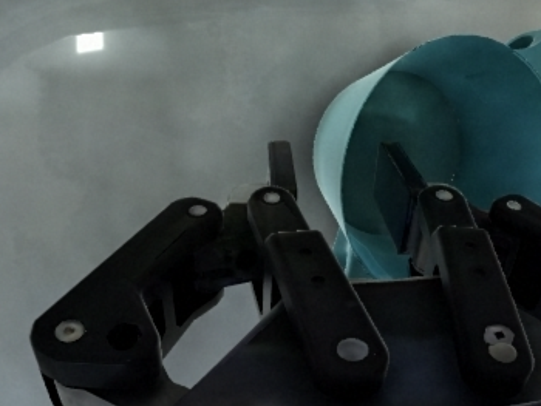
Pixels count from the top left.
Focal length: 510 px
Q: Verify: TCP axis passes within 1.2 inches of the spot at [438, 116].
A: no
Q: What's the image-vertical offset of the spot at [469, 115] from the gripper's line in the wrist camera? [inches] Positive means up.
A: 0.2
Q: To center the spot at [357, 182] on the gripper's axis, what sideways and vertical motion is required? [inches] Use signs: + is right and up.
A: 0.7, -0.9
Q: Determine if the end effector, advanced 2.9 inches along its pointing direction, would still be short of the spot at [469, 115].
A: no
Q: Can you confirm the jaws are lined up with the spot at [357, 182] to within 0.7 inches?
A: no
